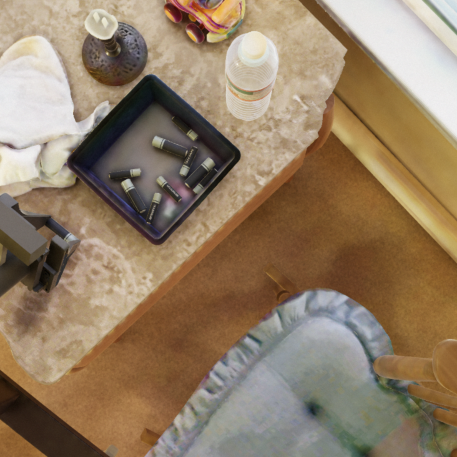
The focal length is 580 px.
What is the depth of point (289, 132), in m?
0.84
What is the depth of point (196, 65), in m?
0.84
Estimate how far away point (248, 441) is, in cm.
91.5
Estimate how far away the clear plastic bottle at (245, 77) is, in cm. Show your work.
Real span ≈ 6.3 cm
Edge pixels: (225, 77), (275, 77)
Span in the image = 275 − 225 = 50 px
Depth = focal length × real span / span in the image = 580 × 6.3 / 50 = 73.1 cm
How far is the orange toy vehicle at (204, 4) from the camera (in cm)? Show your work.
Real span ≈ 11.3 cm
Edge pixels: (164, 4), (245, 4)
Span in the image = 245 − 164 = 81 px
Depth = focal length × real span / span in the image = 580 × 11.3 / 81 = 80.9 cm
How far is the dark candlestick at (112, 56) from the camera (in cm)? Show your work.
Real span ≈ 9.4 cm
Edge pixels: (85, 68), (146, 42)
Span in the image = √((146 − 85)² + (68 − 42)²) = 66 px
Depth = focal length × real span / span in the image = 580 × 9.4 / 66 = 82.6 cm
